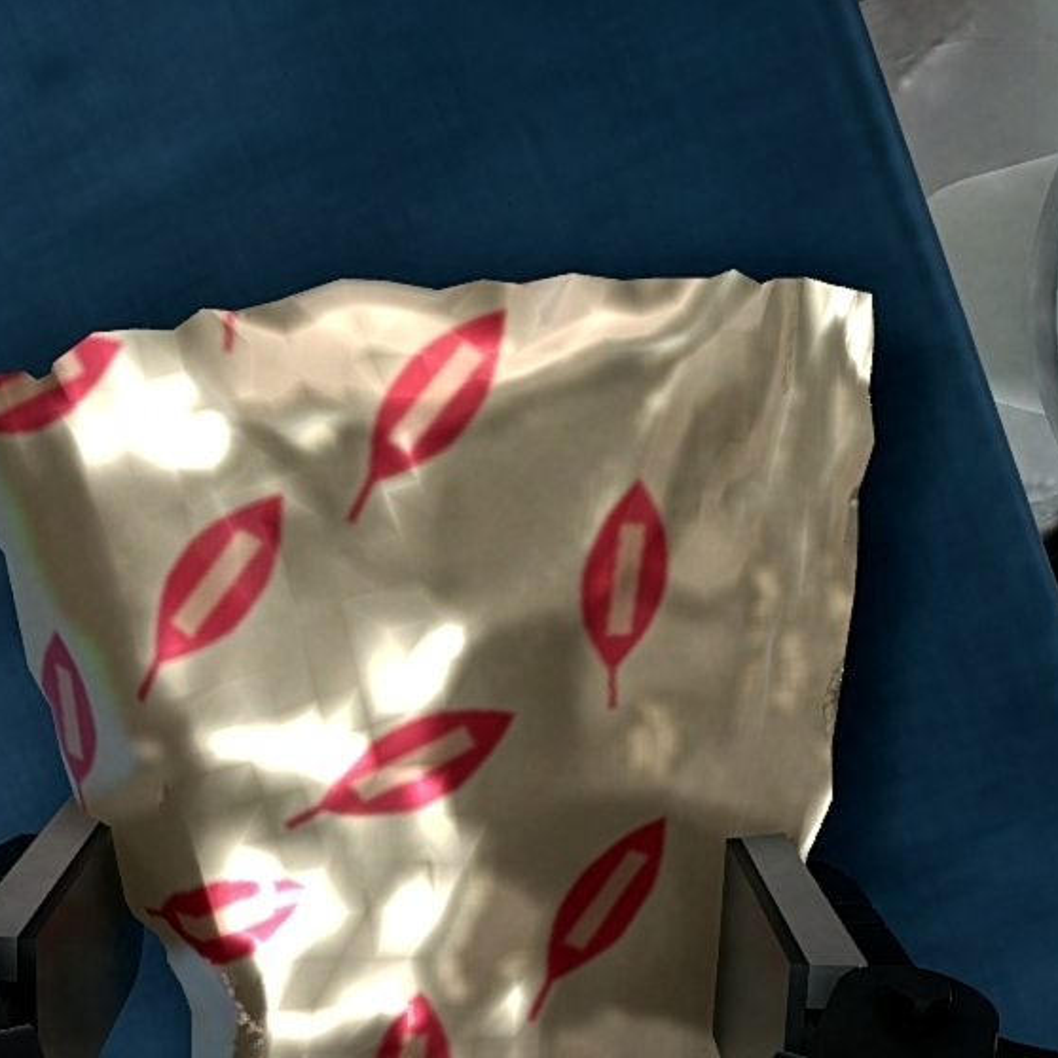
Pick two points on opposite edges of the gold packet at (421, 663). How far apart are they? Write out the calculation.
Physical size ≈ 8.2 cm
Edges: (28, 663), (843, 663)
Size in the image = 843 − 28 = 815 px
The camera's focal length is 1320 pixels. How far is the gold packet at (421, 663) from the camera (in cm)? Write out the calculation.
Depth = focal length × physical size / size in the image = 1320 × 8.2 / 815 = 13.3 cm
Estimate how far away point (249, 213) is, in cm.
15.0
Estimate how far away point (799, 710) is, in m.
0.14
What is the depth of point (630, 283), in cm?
12.5
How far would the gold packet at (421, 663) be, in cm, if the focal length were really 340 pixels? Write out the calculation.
Depth = focal length × physical size / size in the image = 340 × 8.2 / 815 = 3.4 cm
